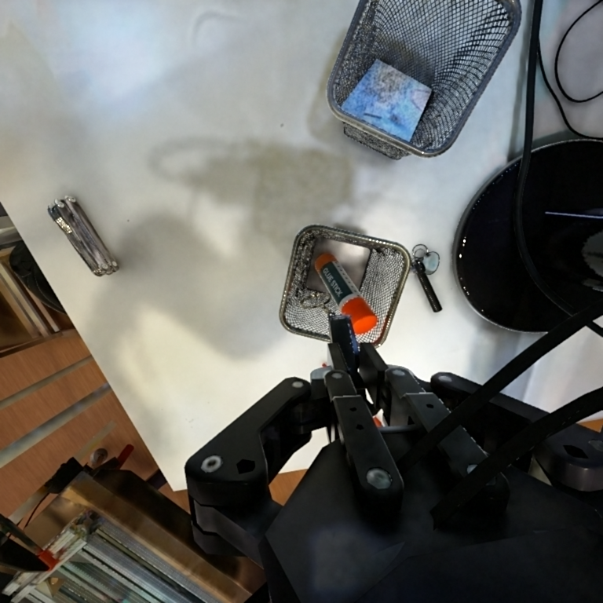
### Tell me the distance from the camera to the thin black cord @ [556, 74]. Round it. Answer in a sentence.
The camera's distance to the thin black cord @ [556, 74] comes out to 10 in.

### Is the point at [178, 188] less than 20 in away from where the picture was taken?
yes

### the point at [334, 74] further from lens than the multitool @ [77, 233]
no

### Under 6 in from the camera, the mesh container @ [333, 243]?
no

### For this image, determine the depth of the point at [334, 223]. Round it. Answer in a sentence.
From where the picture was taken, the point at [334, 223] is about 13 in away.

